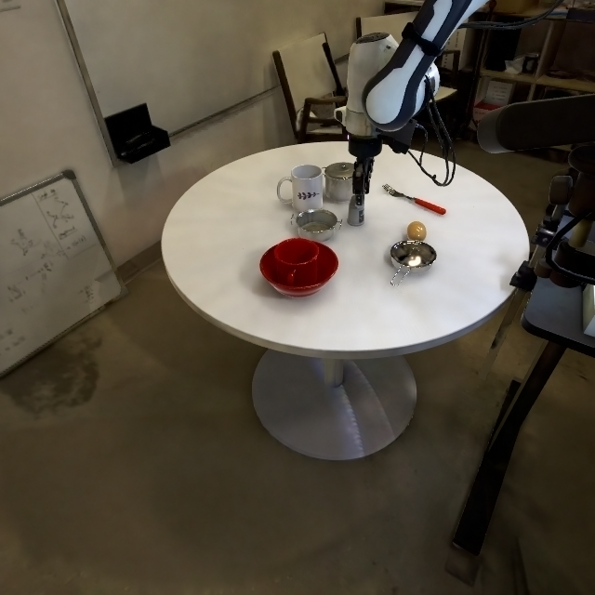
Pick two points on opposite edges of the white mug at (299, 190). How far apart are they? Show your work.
Actual size ≈ 12.0 cm
Edge pixels: (299, 165), (299, 211)
Size in pixels = 211 − 165 = 46 px
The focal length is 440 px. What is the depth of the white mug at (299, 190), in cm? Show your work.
Depth = focal length × actual size ÷ size in pixels = 440 × 12.0 ÷ 46 = 114.8 cm
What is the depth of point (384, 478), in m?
1.384
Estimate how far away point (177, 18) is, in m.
1.791
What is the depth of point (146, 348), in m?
1.813
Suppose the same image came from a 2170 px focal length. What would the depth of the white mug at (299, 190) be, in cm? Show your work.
Depth = focal length × actual size ÷ size in pixels = 2170 × 12.0 ÷ 46 = 566.1 cm
